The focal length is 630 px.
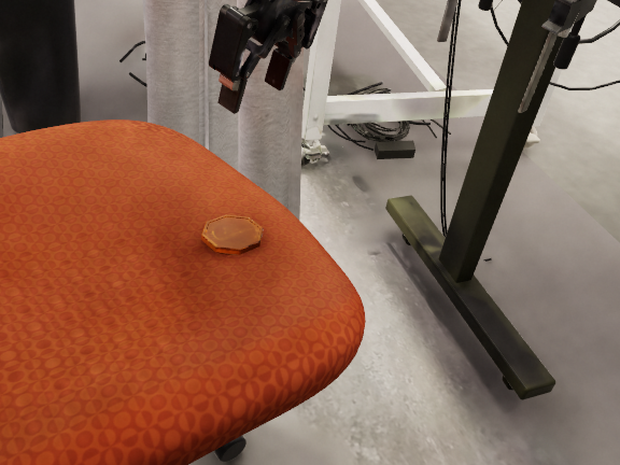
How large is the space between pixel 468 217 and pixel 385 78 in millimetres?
1145

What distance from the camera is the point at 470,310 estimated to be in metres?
1.303

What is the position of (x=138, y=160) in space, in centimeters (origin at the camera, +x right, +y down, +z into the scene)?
(-21.2, -8.8, 77.7)

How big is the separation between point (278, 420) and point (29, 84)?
1127 millimetres

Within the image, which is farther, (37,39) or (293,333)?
(37,39)

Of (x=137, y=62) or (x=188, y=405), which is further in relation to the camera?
(x=137, y=62)

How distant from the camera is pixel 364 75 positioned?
7.495 feet

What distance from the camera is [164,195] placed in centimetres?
74.2

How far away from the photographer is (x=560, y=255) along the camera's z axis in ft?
5.345

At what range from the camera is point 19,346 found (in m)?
0.555

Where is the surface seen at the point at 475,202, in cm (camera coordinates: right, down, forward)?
(32.6, -5.8, 124.7)

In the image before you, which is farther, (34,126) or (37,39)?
(34,126)

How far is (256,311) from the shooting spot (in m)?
0.591

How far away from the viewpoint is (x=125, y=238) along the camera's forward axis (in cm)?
69.0

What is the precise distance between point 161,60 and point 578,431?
3.431 ft

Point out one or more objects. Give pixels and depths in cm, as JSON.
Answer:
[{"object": "orange octagonal block", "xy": [235, 240], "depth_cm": 67.7}]

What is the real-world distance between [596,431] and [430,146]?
0.996 m

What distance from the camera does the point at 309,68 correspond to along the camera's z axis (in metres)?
1.640
